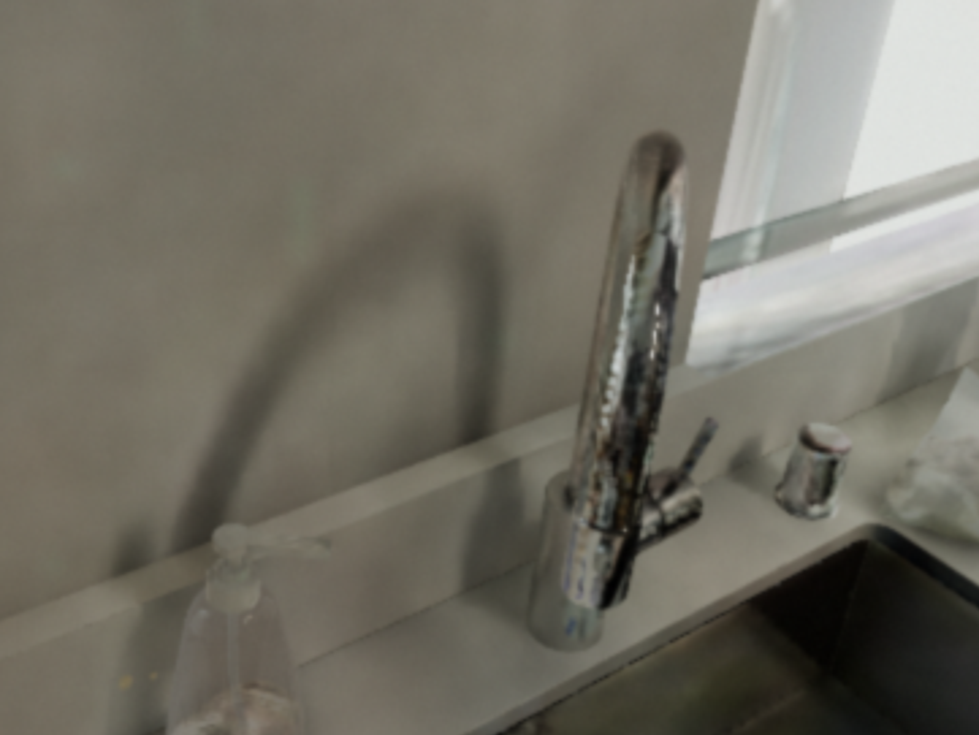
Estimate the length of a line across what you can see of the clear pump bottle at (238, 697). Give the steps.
Real size ≈ 7.3 cm
Edge pixels: (170, 697), (300, 697)
Apparent size = 300 - 170 = 130 px
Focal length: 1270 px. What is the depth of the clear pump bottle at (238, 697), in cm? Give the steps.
Distance from the camera = focal length × real size / apparent size = 1270 × 7.3 / 130 = 71.3 cm
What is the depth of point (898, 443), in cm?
105.9
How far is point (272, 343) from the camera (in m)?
0.694
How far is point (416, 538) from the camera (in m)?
0.806
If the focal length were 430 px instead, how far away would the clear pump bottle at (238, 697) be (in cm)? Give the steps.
Distance from the camera = focal length × real size / apparent size = 430 × 7.3 / 130 = 24.1 cm
